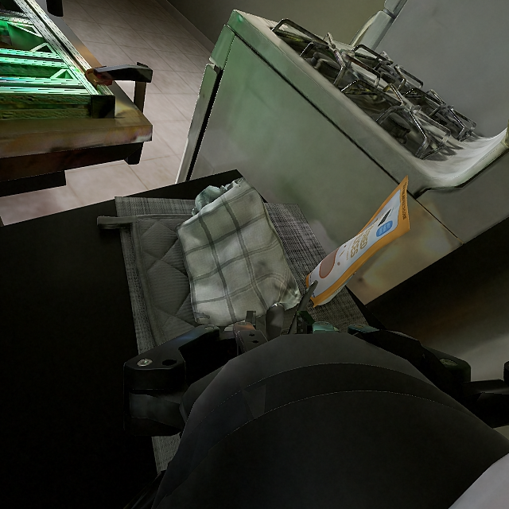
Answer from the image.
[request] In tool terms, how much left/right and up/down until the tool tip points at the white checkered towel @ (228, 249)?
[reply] 1.8 in left and 2.0 in up
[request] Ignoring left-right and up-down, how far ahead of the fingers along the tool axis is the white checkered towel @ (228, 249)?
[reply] 5.0 in
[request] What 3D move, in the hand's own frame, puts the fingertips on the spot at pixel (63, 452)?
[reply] 6.6 in left, 4.2 in down and 0.5 in forward
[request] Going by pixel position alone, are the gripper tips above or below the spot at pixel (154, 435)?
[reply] above
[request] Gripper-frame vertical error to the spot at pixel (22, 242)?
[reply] 2.3 in up
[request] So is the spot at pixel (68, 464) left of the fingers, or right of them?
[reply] left
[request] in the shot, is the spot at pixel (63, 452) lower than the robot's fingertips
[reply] yes
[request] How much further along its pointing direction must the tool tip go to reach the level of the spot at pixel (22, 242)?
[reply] 3.8 in
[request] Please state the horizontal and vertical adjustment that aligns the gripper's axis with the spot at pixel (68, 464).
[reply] 6.4 in left and 4.5 in down
